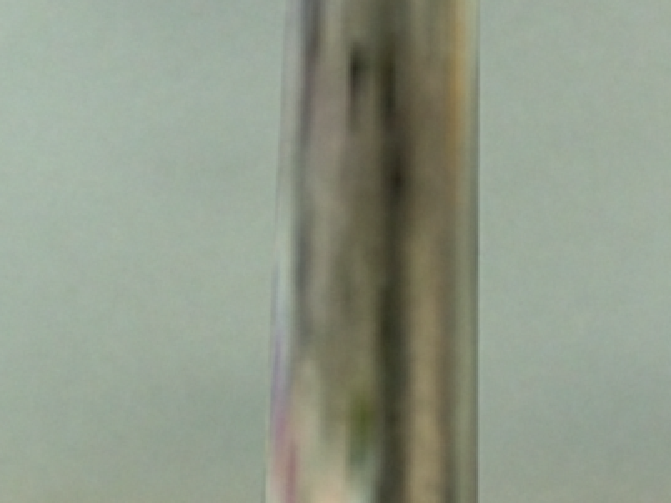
In this photo, of point [385, 92] and point [208, 150], the one closer to the camera is point [385, 92].
Measured from the camera, point [80, 500] is sixty-five centimetres away.
Point [528, 197] lies at roughly forty-five centimetres from the camera.
Point [600, 240] sits forty-six centimetres from the camera.
